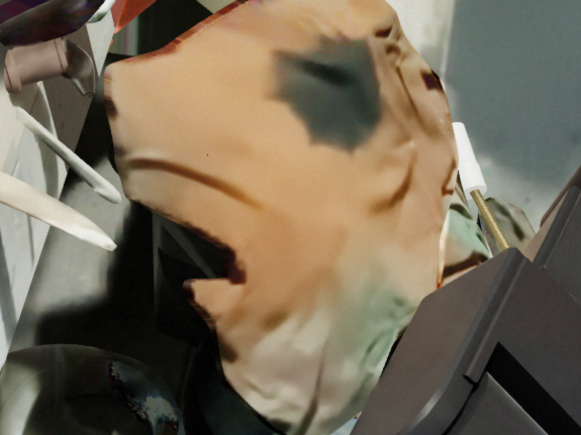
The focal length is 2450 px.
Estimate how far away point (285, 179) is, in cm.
162.8
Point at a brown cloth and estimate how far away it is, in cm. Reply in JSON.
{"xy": [301, 144], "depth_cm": 163.9}
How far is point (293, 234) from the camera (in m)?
1.648
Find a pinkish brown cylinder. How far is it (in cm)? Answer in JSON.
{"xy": [64, 59], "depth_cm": 155.2}
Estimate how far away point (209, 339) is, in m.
1.857
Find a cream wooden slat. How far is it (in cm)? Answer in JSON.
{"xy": [0, 188], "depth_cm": 152.0}
